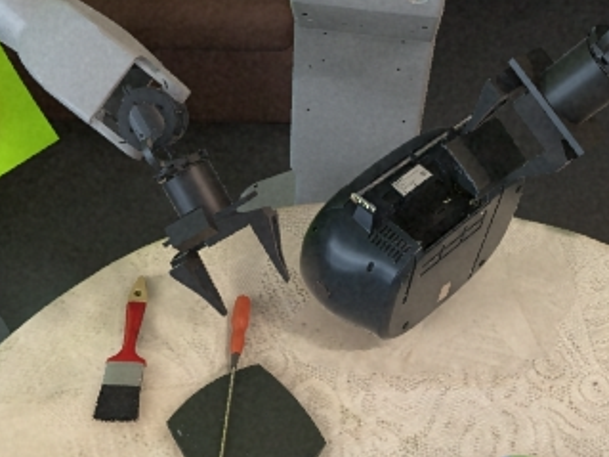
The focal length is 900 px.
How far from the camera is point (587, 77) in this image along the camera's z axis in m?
0.756

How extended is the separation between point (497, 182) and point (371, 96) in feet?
1.351

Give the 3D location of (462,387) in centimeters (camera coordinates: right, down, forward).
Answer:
(18.5, 18.4, 106.7)

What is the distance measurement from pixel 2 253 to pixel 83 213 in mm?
224

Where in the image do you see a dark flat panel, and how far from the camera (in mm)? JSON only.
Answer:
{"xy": [289, 440], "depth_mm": 999}

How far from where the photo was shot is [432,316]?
44.60 inches

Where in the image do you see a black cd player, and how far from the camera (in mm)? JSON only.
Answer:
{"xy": [386, 282], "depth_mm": 959}

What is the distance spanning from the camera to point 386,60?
1.191 meters

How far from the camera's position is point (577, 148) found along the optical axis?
77.6 centimetres

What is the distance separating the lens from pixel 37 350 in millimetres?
1072

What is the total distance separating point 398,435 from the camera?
3.354 ft

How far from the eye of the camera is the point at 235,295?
113.8cm

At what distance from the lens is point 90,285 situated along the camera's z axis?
3.733 ft

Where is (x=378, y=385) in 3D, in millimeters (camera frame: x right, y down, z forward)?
(87, 182, 1064)

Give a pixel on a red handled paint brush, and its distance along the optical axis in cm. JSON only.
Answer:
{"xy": [126, 408], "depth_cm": 101.8}
